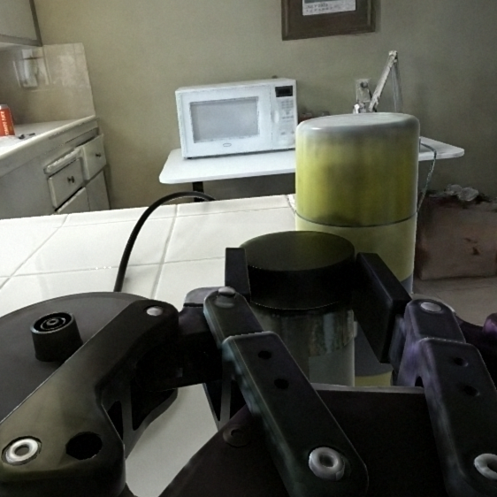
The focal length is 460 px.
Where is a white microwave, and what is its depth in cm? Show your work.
Location: (201, 113)
Opposite edges: (178, 123), (297, 112)
Apparent span = √((297 − 178)² + (123 − 112)²) = 120 px
Actual span ≈ 53.5 cm
Distance = focal length × actual span / apparent span = 460 × 53.5 / 120 = 205.1 cm
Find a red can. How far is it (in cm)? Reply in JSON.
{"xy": [2, 110], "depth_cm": 175.2}
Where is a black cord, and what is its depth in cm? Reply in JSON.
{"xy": [168, 197], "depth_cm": 54.7}
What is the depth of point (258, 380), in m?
0.086
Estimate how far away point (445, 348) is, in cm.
9.8
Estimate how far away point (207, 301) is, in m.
0.122
